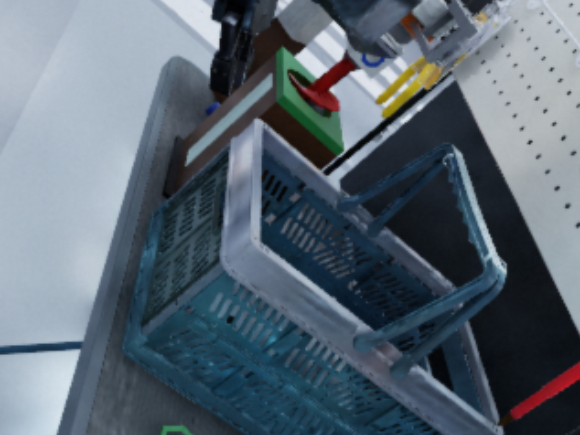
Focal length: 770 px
distance camera to the spot at pixel <513, 404> ... 28.6 in.
depth reading for the pliers at <427, 77> ... 38.5 in.
the spot at pixel <273, 229> range from camera ... 30.3 in.
